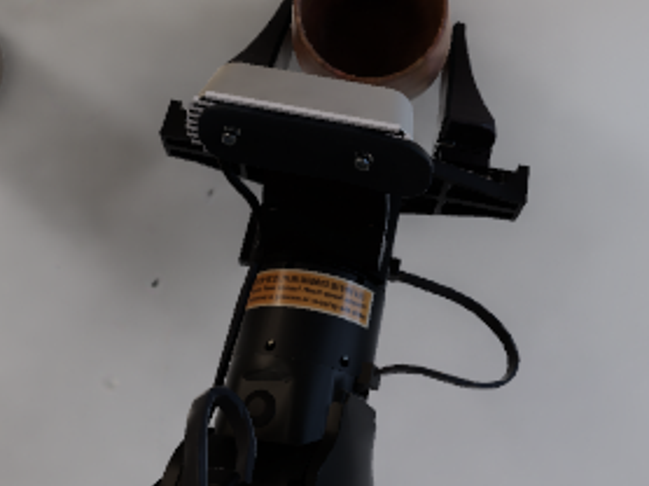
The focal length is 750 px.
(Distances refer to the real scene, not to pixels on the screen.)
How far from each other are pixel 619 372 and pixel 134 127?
29.3 centimetres

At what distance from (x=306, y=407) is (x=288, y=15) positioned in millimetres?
188

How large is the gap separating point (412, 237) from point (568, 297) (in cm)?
9.0

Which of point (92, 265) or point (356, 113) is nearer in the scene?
point (356, 113)

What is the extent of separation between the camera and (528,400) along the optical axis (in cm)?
40.1

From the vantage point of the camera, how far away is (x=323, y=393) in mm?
276

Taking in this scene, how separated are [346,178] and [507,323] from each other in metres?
0.18

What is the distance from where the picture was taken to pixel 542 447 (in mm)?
401

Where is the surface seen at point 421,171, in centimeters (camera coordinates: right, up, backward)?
(3.3, 2.4, -24.9)

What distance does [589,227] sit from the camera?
396mm

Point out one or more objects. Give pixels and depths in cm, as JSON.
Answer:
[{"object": "brown wooden cup", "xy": [356, 15], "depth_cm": 38.6}]

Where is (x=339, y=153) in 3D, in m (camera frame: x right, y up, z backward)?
(0.005, 0.030, -0.251)

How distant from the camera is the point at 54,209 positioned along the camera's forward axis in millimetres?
417

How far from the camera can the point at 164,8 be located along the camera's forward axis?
41.0cm

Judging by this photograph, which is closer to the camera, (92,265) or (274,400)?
(274,400)

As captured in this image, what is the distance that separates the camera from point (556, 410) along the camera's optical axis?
1.311 ft

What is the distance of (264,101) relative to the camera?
248mm

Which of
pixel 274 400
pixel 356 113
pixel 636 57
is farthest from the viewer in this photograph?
pixel 636 57
